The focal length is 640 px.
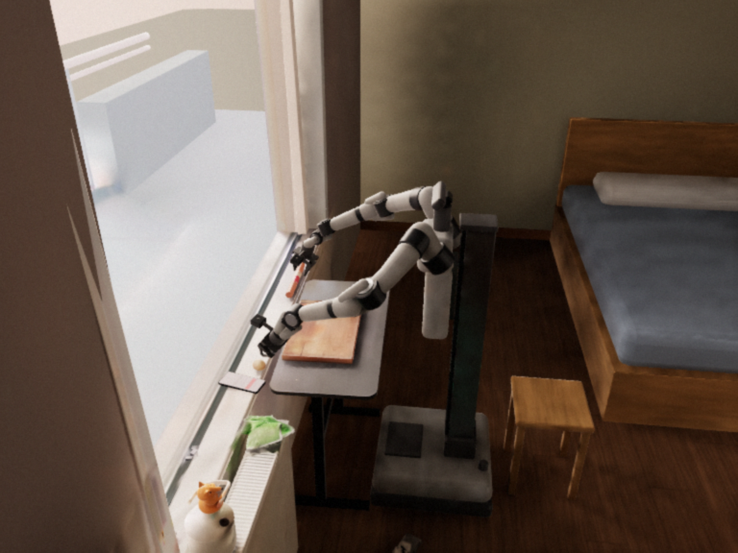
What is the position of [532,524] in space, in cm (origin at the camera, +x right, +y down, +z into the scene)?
(65.8, 99.7, 256.0)

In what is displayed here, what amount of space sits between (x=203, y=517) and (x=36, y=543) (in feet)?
1.992

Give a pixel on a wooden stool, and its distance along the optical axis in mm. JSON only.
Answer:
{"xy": [568, 404], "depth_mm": 2578}

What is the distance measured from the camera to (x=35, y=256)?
963 mm

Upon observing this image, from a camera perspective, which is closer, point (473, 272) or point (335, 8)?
point (473, 272)

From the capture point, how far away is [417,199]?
2.307 meters

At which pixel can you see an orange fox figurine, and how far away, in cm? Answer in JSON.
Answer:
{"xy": [205, 494], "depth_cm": 154.9}

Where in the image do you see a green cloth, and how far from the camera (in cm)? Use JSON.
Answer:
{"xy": [279, 430], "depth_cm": 198.8}

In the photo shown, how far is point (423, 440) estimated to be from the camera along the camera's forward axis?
2698mm

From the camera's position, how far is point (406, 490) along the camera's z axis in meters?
2.510

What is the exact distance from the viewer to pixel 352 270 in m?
4.426

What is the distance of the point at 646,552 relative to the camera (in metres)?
2.449

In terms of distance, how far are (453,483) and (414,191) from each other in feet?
3.757

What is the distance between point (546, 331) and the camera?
3.773m

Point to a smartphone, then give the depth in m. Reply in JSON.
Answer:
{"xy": [230, 380], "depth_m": 2.243}

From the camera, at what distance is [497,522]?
2.567 meters

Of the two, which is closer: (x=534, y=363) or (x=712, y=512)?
(x=712, y=512)

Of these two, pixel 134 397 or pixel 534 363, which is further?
pixel 534 363

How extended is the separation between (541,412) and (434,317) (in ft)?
2.128

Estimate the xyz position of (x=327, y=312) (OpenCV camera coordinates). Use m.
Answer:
(-0.132, 0.113, 2.007)

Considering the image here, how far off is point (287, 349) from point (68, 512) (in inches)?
51.40
